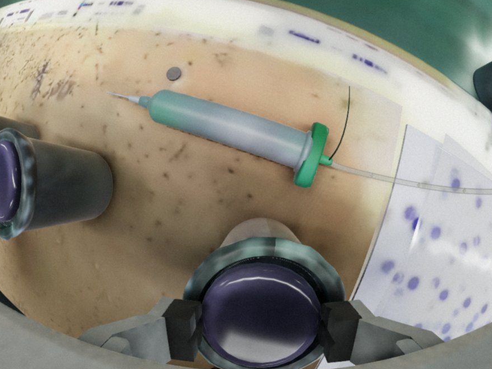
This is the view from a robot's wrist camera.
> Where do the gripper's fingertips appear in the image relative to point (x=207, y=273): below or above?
below
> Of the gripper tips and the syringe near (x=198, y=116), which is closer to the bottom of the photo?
the gripper tips
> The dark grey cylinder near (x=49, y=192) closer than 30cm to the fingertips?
yes
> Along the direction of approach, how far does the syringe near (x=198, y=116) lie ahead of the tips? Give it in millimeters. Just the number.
70
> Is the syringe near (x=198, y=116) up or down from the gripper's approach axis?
up
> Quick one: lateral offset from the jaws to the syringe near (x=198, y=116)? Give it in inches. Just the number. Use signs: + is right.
-1.6
